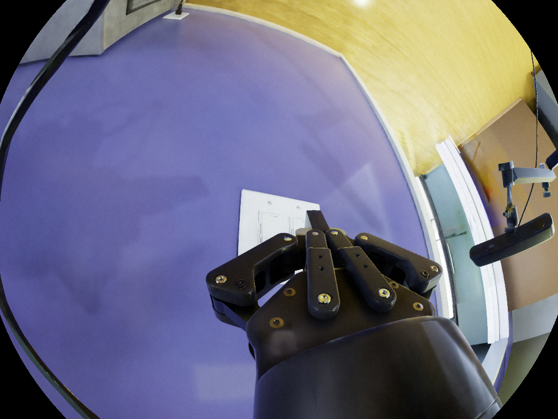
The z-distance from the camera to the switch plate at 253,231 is 0.260 m.
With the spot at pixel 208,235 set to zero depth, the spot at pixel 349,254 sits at -0.143 m.
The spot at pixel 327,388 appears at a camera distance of 0.029 m.
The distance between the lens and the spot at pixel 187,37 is 0.433 m.
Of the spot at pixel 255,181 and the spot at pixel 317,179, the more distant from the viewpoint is the spot at pixel 317,179.
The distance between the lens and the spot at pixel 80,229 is 0.166 m.
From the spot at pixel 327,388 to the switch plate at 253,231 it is 0.236 m.
